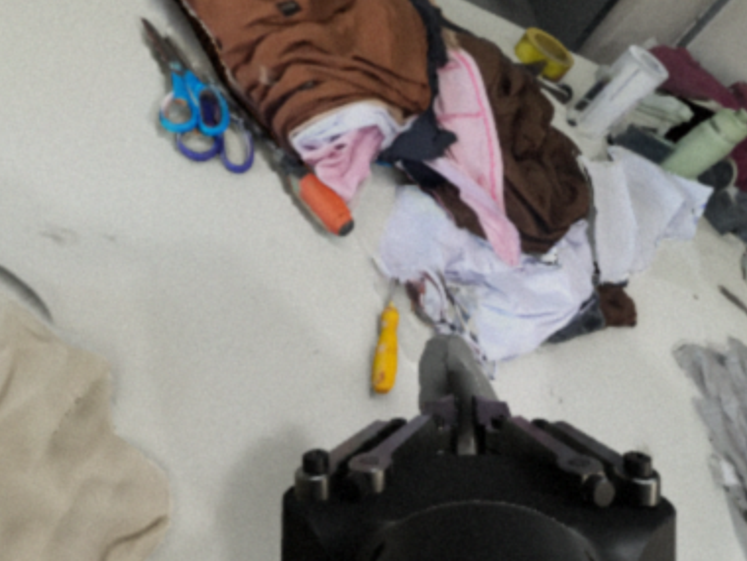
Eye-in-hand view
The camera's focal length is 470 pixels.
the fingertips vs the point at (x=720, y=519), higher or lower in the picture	higher
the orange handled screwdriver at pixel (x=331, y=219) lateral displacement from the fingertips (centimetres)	12.7 to the left
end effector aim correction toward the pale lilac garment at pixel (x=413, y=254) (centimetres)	4.7 to the left, then 6.8 up
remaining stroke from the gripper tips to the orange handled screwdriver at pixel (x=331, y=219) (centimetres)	24.5
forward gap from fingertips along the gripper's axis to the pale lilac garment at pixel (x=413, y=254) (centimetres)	29.2
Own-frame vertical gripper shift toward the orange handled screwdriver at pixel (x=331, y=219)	up
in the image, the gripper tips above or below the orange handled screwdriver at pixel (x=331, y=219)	below
